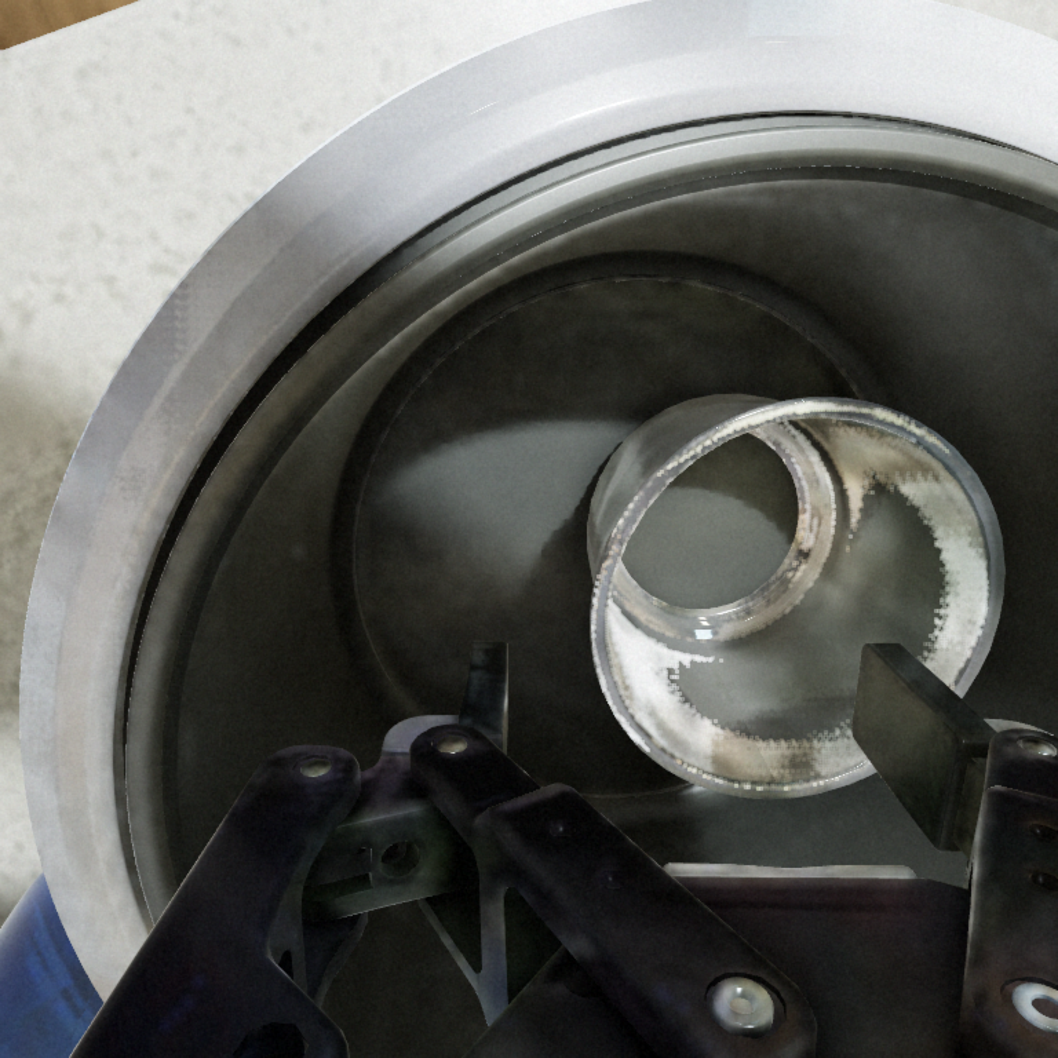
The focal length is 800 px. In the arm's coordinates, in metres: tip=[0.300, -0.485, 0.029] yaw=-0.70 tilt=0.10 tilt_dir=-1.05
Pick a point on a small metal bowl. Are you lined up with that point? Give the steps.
Small metal bowl: at (708, 701)
Going straight down, the gripper lands at: (597, 525)
Offset right in the picture ≈ 0.030 m
Offset up in the picture ≈ -0.045 m
Picture right, in the arm's axes = (cos(yaw), sin(yaw)) = (cos(-0.70), sin(-0.70)) = (0.765, -0.644)
Picture up, in the arm's axes = (-sin(yaw), cos(yaw)) = (0.644, 0.765)
Move = offset right × picture right + offset up × picture up = 0.030 × (0.765, -0.644) + (-0.045) × (0.644, 0.765) = (-0.006, -0.054) m
Goal = tip + move = (0.300, -0.485) + (-0.006, -0.054) = (0.294, -0.539) m
Distance to move = √((-0.006)² + (-0.054)²) = 0.054 m
Lined up (within 0.02 m)? 0.054 ≥ 0.02, so no
